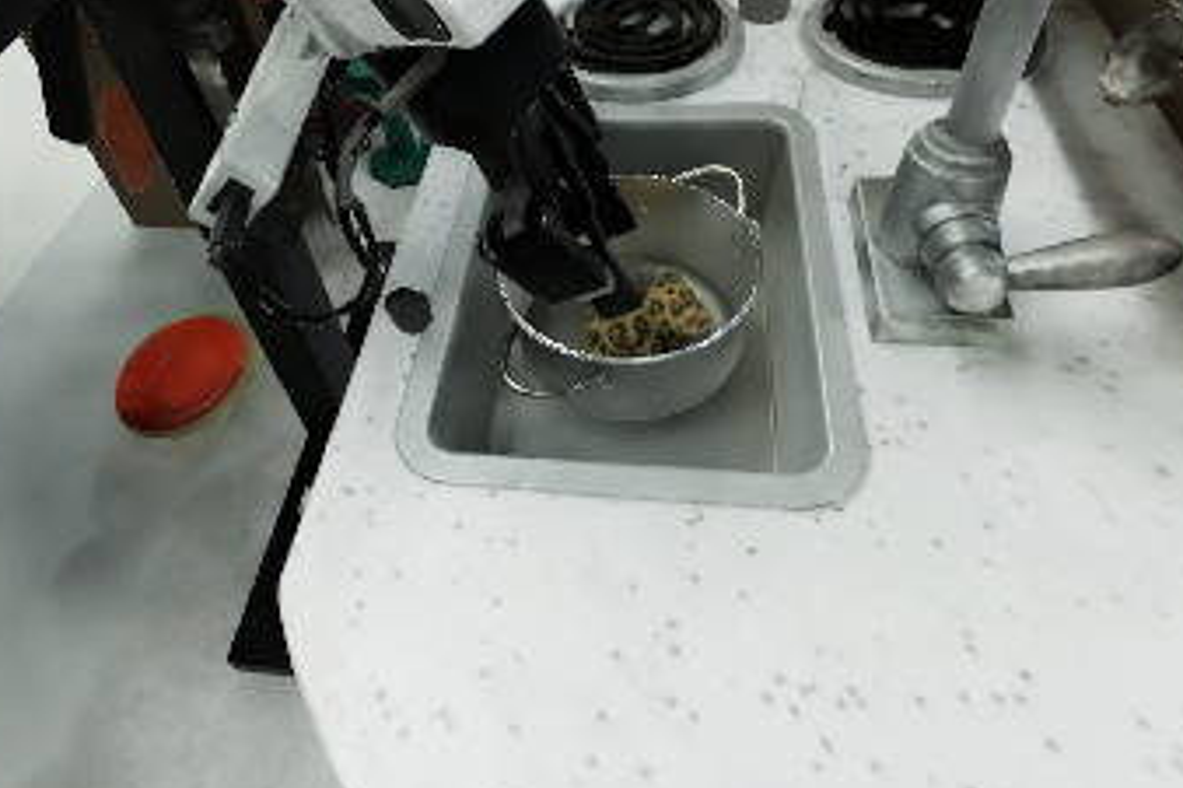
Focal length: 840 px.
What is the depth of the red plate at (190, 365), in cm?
105.1
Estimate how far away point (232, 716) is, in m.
0.830
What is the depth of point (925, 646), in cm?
26.7
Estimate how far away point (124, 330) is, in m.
1.230
